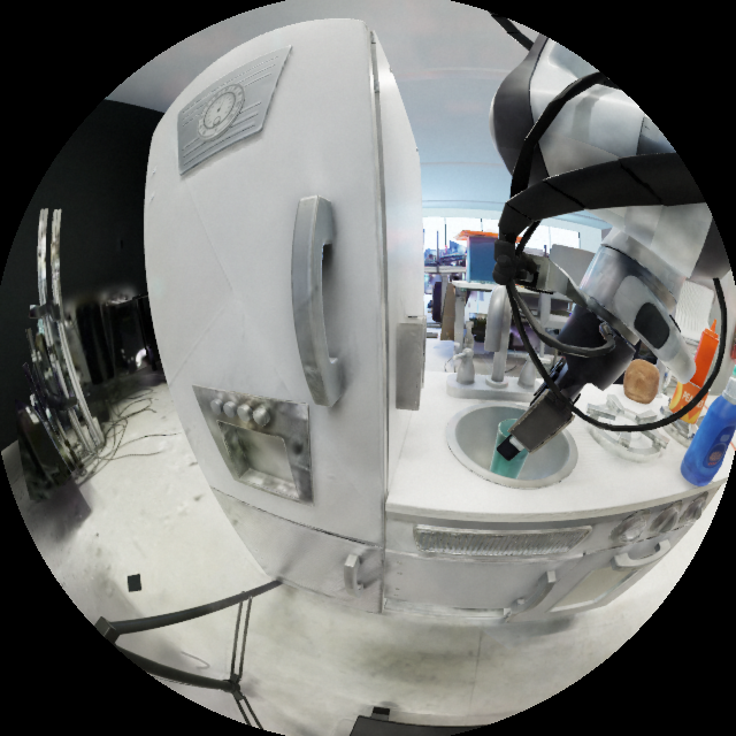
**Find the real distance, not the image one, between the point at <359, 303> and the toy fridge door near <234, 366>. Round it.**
About 12 cm, straight-line.

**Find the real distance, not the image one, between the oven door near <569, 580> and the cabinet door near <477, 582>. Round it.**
About 14 cm, straight-line.

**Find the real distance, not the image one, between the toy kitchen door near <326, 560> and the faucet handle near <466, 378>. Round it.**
About 33 cm, straight-line.

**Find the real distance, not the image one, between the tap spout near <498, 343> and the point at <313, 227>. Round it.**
About 23 cm, straight-line.

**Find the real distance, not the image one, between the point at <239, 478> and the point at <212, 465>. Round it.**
About 5 cm, straight-line.

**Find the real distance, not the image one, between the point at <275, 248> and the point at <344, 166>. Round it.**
About 7 cm, straight-line.

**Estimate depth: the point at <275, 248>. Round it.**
Its depth is about 15 cm.

